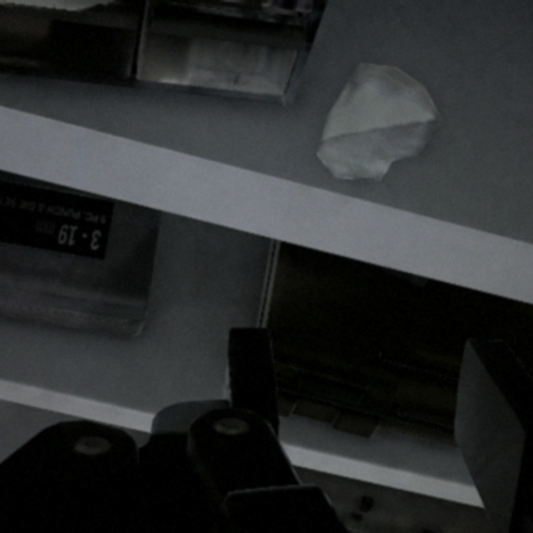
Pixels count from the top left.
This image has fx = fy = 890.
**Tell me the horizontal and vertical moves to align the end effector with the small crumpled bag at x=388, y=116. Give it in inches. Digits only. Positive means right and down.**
(1.9, -0.4)

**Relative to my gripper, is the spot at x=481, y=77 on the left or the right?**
right

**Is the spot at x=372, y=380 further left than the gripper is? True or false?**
false

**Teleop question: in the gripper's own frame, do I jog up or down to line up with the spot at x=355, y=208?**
down

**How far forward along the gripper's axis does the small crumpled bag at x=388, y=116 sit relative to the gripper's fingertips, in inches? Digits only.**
10.5

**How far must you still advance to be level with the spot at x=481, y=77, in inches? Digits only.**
12.6

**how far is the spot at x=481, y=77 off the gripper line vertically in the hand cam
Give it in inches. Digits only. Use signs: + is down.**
-0.9

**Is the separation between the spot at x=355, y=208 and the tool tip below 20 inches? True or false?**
true

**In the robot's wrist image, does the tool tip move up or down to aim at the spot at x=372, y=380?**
down

